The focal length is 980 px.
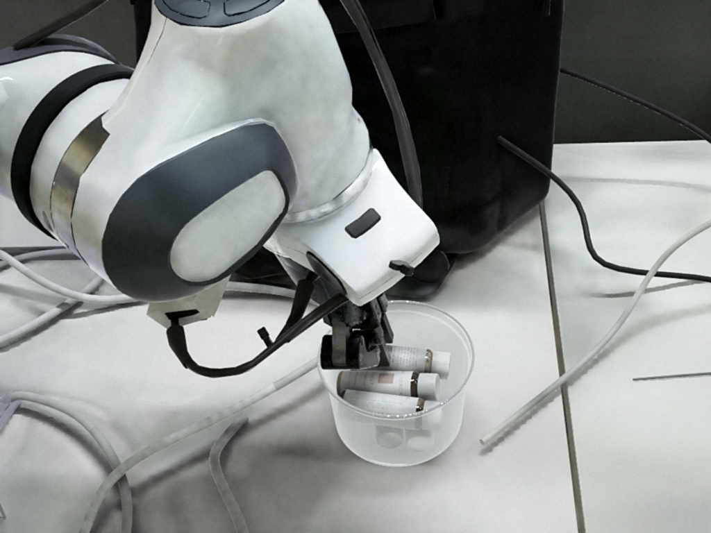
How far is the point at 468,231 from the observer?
2.894ft

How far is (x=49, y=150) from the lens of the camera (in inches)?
19.38

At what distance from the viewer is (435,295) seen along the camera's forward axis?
0.88m

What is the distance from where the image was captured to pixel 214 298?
0.60 m

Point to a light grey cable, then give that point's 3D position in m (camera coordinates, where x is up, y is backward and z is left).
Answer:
[84,420], at (-0.120, -0.771, 0.212)

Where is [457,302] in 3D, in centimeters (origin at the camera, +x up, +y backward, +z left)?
(-3.2, -87.2, -9.1)

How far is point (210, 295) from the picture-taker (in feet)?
1.97

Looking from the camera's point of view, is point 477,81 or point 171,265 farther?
point 477,81

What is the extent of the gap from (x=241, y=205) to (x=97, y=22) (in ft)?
2.01

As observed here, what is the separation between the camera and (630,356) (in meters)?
0.81

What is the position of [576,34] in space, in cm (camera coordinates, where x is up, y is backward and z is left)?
(23.5, -99.7, -22.4)

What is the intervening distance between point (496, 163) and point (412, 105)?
0.328 ft

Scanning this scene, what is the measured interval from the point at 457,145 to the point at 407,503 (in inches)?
11.97

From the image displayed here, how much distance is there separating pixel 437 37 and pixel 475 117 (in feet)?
0.26

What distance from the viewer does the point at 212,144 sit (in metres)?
0.47

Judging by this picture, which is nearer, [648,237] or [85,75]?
[85,75]

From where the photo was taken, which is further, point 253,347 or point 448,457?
point 253,347

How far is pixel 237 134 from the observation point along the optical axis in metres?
0.48
